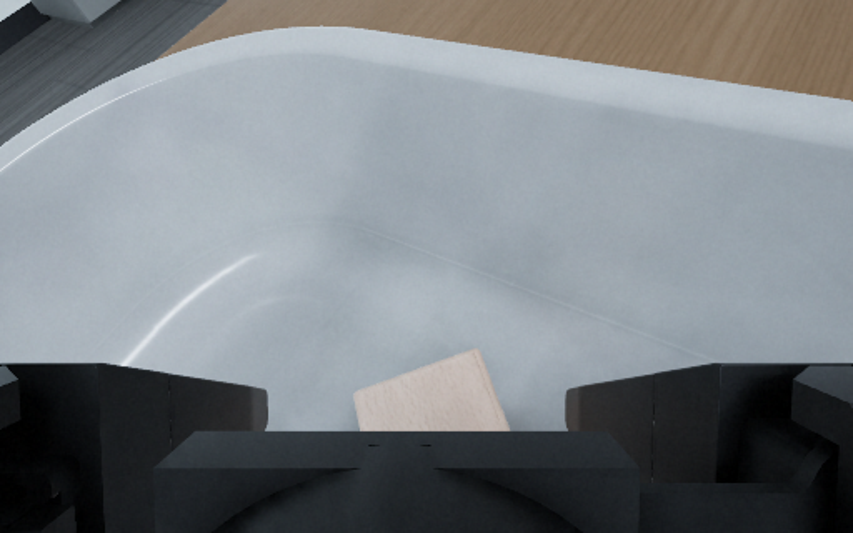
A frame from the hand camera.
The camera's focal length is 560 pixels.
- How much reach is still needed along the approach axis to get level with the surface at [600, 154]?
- I'd say 0.017 m.
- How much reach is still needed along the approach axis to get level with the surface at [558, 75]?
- I'd say 0.017 m.
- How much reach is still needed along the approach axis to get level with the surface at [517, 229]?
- I'd say 0.053 m.
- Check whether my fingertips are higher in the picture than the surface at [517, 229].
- No.
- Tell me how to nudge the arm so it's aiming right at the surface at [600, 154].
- Correction is 0.057 m to the right and 0.074 m up.
